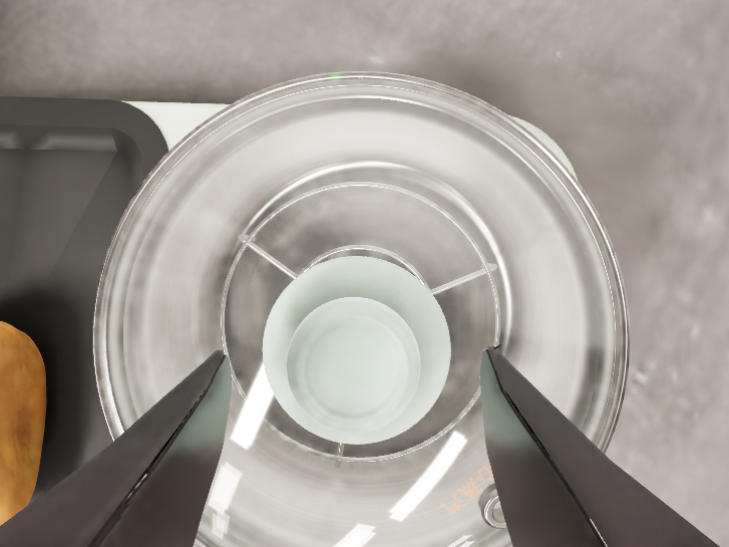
The z-distance from the camera to the spot at 620,215 is 0.31 m.
The z-distance from the camera to the spot at 42,80 is 0.31 m.
The z-distance from the camera to the spot at 660,79 is 0.31 m.
The z-distance from the camera to the spot at 343,65 is 0.31 m.
The z-distance from the camera to the spot at 500,63 is 0.31 m.
The z-distance from the camera to the spot at 641,341 is 0.31 m.
Seen from the camera, the spot at 64,264 lies at a depth of 0.27 m.
From the spot at 64,264 to the spot at 620,215 it is 0.28 m.
